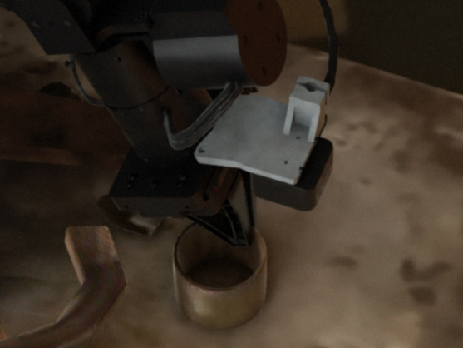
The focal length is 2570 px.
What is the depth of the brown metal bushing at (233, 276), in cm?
163.0
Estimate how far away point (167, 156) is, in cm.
156.8
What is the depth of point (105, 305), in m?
1.42
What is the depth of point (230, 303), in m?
1.63
